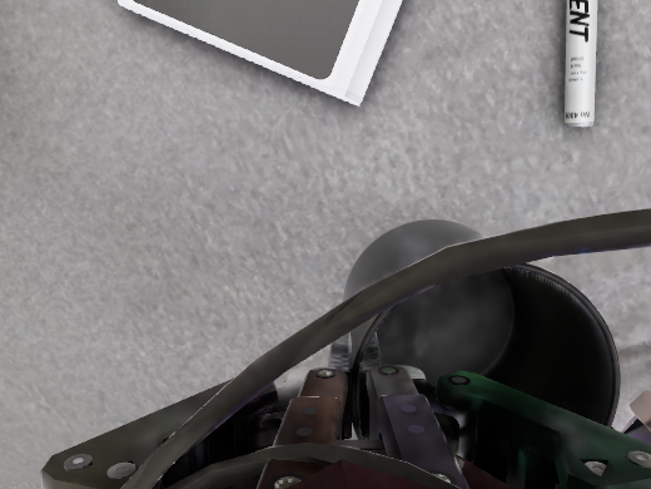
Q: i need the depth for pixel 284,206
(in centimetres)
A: Looks like 30.6 centimetres.
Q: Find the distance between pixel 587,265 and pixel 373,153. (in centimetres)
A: It comes to 12.8 centimetres.
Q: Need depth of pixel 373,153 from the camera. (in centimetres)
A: Somewhere near 29.8 centimetres.
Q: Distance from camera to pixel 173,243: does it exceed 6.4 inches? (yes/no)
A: Yes.
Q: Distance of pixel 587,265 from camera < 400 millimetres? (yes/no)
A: Yes.
